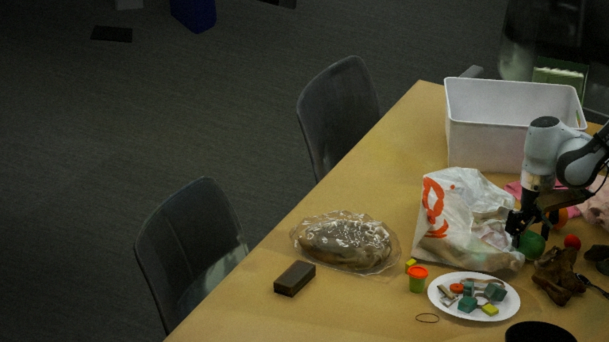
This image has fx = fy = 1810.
(1) Let me know the depth of the white plate at x=505, y=306. (in cm) Just the number.
Solution: 439
(2) Give me the range from the camera to the white plastic bag at x=459, y=211. (in cm) Just the number.
Solution: 458
(3) In this picture, how far from the camera is the dark rectangular block at x=293, y=286, in cm? Just the number.
Solution: 436
(4) Looking at this photo, what's the depth of the point at x=527, y=267, in cm? Just the number.
Solution: 457
